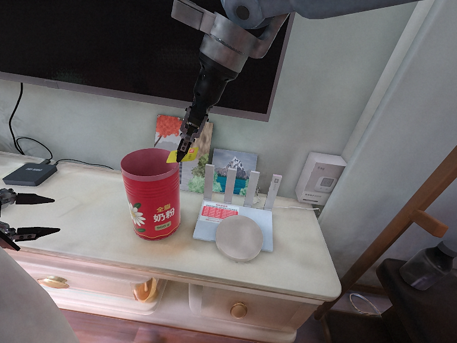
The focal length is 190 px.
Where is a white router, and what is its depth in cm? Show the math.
Position in the image: (209, 208)
Edges: (202, 201), (271, 213)
Size in pixels = sqrt((271 - 202)^2 + (213 - 201)^2) = 70 px
True size ≈ 22.4 cm
Depth = focal length * true size / size in pixels = 190 * 22.4 / 70 = 60.8 cm
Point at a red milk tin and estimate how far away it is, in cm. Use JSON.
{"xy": [158, 177], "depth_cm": 41.7}
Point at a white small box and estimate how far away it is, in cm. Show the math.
Position in the image: (314, 176)
Edges: (310, 203), (329, 154)
Size in pixels = sqrt((329 - 310)^2 + (203 - 154)^2) = 53 px
True size ≈ 18.9 cm
Depth = focal length * true size / size in pixels = 190 * 18.9 / 53 = 67.8 cm
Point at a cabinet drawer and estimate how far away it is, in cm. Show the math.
Position in the image: (211, 303)
Edges: (201, 301), (292, 316)
Size in pixels = sqrt((292 - 201)^2 + (316 - 301)^2) = 92 px
True size ≈ 28.7 cm
Depth = focal length * true size / size in pixels = 190 * 28.7 / 92 = 59.3 cm
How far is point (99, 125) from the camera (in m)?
0.720
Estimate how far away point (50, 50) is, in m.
0.507
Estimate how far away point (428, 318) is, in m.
0.453
